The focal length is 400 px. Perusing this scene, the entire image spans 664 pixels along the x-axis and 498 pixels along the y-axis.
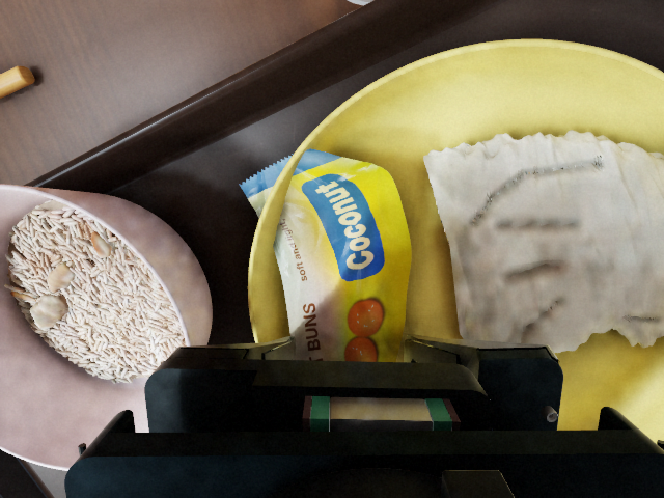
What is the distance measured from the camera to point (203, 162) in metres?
0.168

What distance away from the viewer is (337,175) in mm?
140

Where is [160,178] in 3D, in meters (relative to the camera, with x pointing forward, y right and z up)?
(0.173, -0.075, 0.031)

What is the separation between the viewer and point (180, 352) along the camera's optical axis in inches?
3.70

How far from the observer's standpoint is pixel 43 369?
0.628 feet

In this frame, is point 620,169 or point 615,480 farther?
point 620,169

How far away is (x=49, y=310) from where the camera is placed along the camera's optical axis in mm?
177

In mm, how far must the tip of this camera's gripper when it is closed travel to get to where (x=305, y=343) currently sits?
18

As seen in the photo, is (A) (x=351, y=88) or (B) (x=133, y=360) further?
(B) (x=133, y=360)

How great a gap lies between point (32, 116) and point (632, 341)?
273mm

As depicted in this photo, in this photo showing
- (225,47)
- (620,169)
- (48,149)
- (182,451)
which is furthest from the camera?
(48,149)

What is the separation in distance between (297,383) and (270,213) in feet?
0.268

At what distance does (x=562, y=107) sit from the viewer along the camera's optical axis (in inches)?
5.58

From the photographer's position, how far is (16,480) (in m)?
0.233

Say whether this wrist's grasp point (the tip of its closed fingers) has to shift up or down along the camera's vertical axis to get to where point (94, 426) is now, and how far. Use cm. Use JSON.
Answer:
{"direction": "down", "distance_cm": 3.8}

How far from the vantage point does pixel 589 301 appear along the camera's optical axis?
148 mm

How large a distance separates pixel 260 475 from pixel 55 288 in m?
0.158

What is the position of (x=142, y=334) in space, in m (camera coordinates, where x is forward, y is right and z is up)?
(0.182, -0.087, -0.039)

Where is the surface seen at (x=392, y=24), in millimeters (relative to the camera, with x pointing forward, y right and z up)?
(136, 21, 77)

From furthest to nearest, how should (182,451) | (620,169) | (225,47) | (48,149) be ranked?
(48,149) > (225,47) > (620,169) > (182,451)

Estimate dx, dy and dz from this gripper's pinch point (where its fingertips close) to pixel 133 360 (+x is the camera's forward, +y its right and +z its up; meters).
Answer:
(0.021, -0.102, -0.010)

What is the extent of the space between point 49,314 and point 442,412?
0.182 meters

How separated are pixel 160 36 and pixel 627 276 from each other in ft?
0.660

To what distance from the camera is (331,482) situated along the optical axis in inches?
2.42

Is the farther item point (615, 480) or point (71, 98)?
point (71, 98)

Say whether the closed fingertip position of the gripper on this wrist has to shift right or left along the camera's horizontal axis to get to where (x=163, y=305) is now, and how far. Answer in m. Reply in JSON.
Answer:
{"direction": "left", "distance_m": 0.081}

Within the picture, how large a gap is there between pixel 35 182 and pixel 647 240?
0.237 metres
